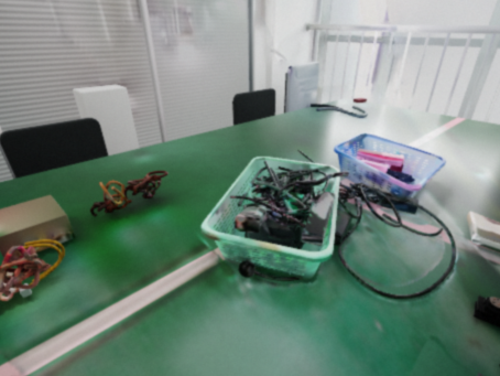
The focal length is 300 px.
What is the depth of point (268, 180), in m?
0.77
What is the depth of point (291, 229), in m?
0.66
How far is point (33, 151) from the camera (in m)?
1.39
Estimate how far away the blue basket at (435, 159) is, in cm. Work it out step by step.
Real size ≈ 32.4 cm
Opposite edges: (333, 149), (428, 180)
Size in the image = √((428 − 333)² + (180 − 149)²) = 100 px
Depth = focal length × real size / size in the image = 300 × 32.4 / 100 = 97.2 cm
